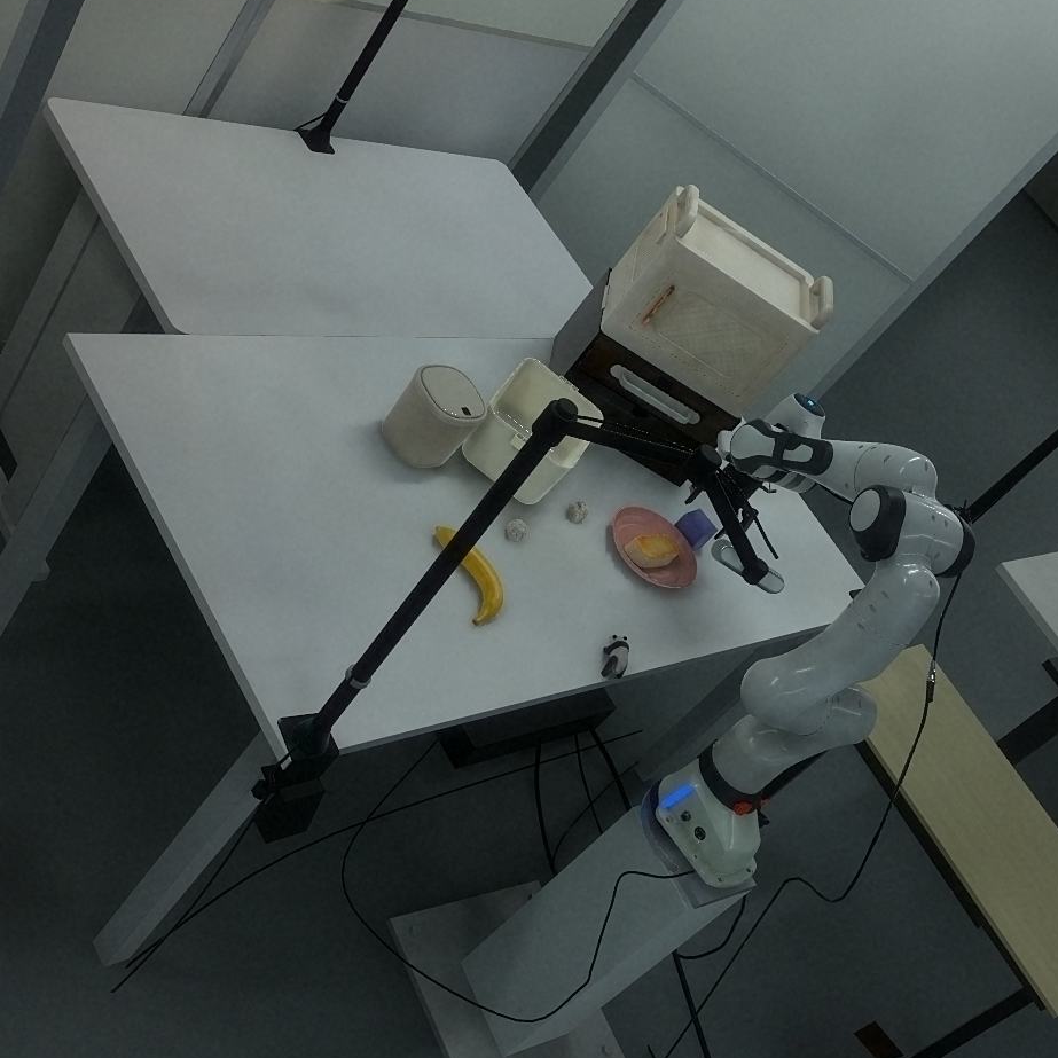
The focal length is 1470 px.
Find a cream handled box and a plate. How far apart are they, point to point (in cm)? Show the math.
Cream handled box: pixel (745, 367), depth: about 285.9 cm
Plate: pixel (631, 517), depth: about 285.7 cm
Difference in the image plane: about 36.8 cm
Depth difference = 285.9 - 285.7 = 0.2 cm
Total distance = sqrt(difference in the image plane^2 + depth difference^2) = sqrt(36.8^2 + 0.2^2) = 36.8 cm
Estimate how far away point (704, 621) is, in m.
2.793
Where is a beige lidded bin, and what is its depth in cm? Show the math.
Location: (414, 417)
Opposite edges: (395, 453), (467, 376)
Size in pixels = sqrt((467 - 395)^2 + (453 - 376)^2) = 105 px
Actual size: about 18.7 cm
Distance = focal length * actual size / size in pixels = 1470 * 18.7 / 105 = 261.8 cm
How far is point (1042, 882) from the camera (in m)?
2.993
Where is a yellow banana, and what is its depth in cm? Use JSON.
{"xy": [491, 598], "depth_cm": 243.5}
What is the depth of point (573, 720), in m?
3.437
